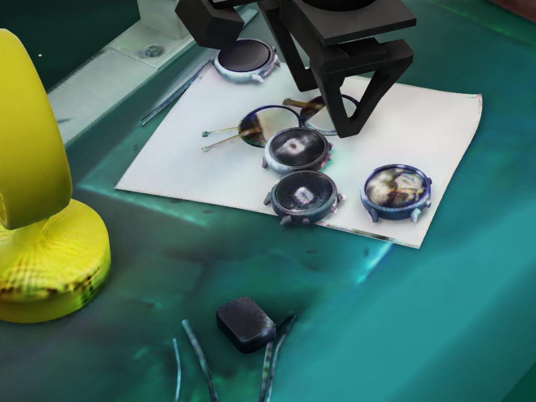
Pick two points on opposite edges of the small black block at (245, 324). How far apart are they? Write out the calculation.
Real size ≈ 2.7 cm
Endpoints: (228, 339), (262, 310)
Size in pixels = √((262 − 228)² + (339 − 310)²) = 45 px
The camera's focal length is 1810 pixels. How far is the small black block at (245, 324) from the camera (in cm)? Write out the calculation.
Distance from the camera = focal length × real size ÷ size in pixels = 1810 × 2.7 ÷ 45 = 108.6 cm
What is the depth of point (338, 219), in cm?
117.2
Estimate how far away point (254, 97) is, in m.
1.267
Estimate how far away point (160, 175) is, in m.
1.213
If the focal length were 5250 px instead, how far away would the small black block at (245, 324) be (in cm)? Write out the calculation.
Distance from the camera = focal length × real size ÷ size in pixels = 5250 × 2.7 ÷ 45 = 315.0 cm
